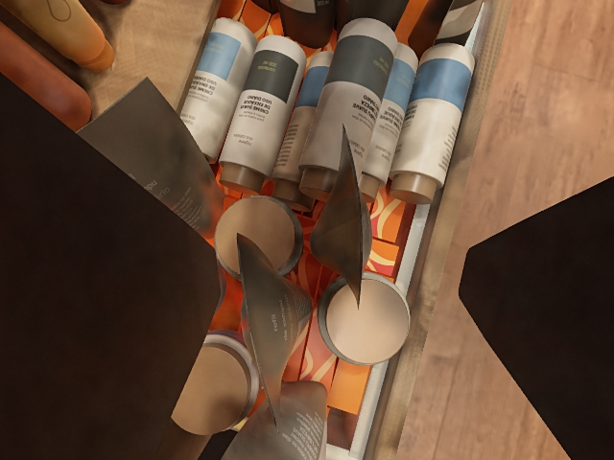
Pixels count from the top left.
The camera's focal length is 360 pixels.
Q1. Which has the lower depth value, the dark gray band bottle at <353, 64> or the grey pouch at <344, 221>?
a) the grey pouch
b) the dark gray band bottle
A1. a

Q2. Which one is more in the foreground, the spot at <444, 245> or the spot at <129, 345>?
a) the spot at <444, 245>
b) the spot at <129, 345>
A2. b

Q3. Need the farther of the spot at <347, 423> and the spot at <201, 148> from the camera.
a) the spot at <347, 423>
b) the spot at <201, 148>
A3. a

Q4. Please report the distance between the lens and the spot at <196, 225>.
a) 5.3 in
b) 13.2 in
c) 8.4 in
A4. b

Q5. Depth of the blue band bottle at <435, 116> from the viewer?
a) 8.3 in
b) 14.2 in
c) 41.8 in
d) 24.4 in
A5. b

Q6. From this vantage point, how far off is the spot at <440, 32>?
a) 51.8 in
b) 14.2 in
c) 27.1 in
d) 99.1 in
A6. b

